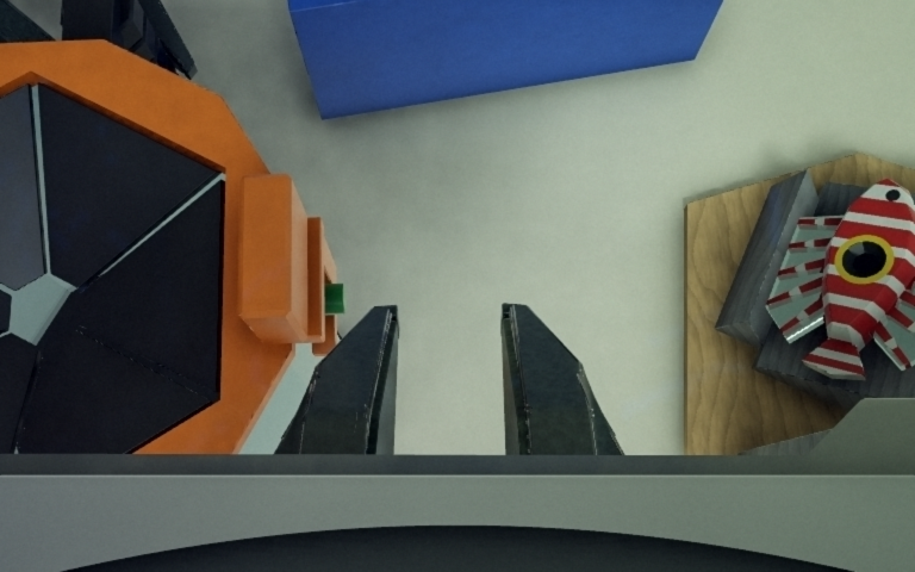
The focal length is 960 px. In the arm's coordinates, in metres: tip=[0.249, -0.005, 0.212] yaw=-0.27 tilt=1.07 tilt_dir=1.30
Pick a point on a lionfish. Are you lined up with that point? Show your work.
Lionfish: pixel (864, 305)
Where the gripper would land if it went straight down: (450, 445)
Offset right in the picture ≈ 0.116 m
Offset up in the picture ≈ 0.035 m
Picture right, in the arm's axes = (cos(yaw), sin(yaw)) = (cos(-0.27), sin(-0.27)) = (0.964, -0.267)
Picture up, in the arm's axes = (-sin(yaw), cos(yaw)) = (0.267, 0.964)
Move = offset right × picture right + offset up × picture up = 0.116 × (0.964, -0.267) + 0.035 × (0.267, 0.964) = (0.121, 0.003) m
New position = tip + move = (0.249, -0.005) + (0.121, 0.003) = (0.370, -0.002) m
Distance to move = √(0.121² + 0.003²) = 0.121 m
Lined up (within 0.02 m)? 0.121 ≥ 0.02, so no
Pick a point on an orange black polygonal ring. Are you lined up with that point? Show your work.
Orange black polygonal ring: pixel (185, 297)
Where the gripper would land if it went straight down: (450, 445)
Offset right in the picture ≈ -0.052 m
Offset up in the picture ≈ 0.015 m
Picture right, in the arm's axes = (cos(yaw), sin(yaw)) = (cos(-0.27), sin(-0.27)) = (0.964, -0.267)
Picture up, in the arm's axes = (-sin(yaw), cos(yaw)) = (0.267, 0.964)
Move = offset right × picture right + offset up × picture up = -0.052 × (0.964, -0.267) + 0.015 × (0.267, 0.964) = (-0.046, 0.028) m
New position = tip + move = (0.249, -0.005) + (-0.046, 0.028) = (0.203, 0.023) m
Distance to move = √((-0.046)² + 0.028²) = 0.054 m
Lined up (within 0.02 m)? 0.054 ≥ 0.02, so no
